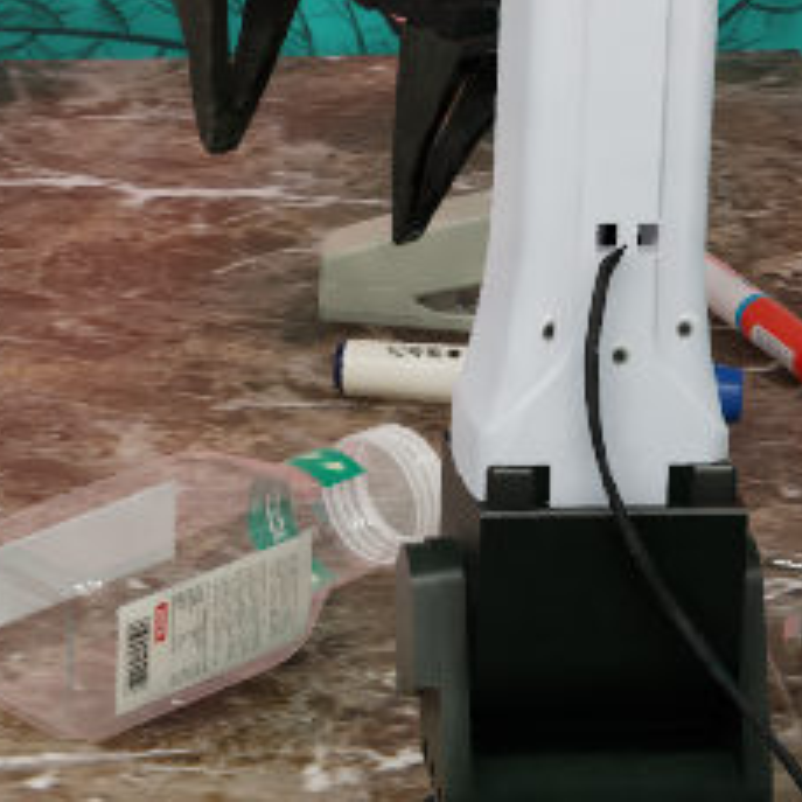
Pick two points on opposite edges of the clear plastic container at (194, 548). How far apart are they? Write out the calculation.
Real span ≈ 7.1 cm
Edges: (143, 462), (231, 682)
Span in pixels = √((231 - 143)² + (682 - 462)²) = 237 px
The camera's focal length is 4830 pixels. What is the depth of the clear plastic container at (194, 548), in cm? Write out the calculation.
Distance = focal length · real span / span in pixels = 4830 · 7.1 / 237 = 144.7 cm
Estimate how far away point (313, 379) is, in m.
1.63
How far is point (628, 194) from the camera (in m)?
1.15
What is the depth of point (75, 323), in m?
1.67
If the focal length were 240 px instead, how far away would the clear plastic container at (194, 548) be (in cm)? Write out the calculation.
Distance = focal length · real span / span in pixels = 240 · 7.1 / 237 = 7.2 cm
